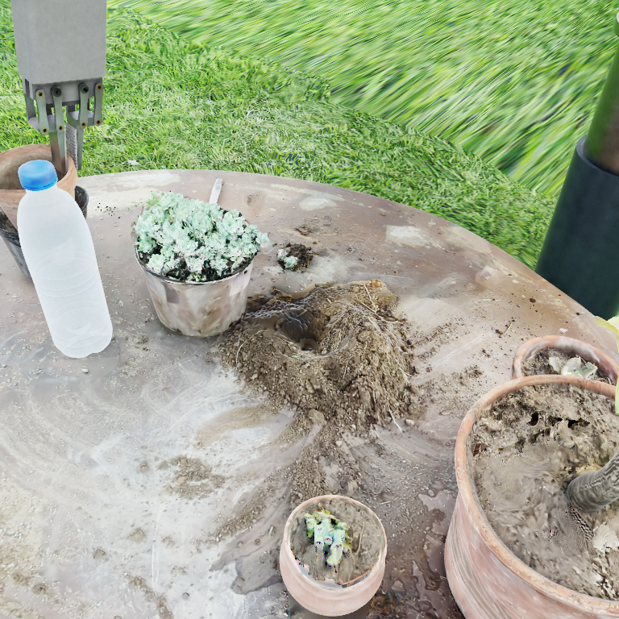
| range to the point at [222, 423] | 0.734 metres |
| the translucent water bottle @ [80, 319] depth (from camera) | 0.744 metres |
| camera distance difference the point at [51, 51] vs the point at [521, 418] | 0.201 metres |
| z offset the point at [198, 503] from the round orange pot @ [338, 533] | 0.109 metres |
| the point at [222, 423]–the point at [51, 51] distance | 0.454 metres |
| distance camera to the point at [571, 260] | 1.066 metres |
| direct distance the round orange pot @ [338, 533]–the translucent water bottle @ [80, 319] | 0.378 metres |
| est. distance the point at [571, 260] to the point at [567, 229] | 0.052 metres |
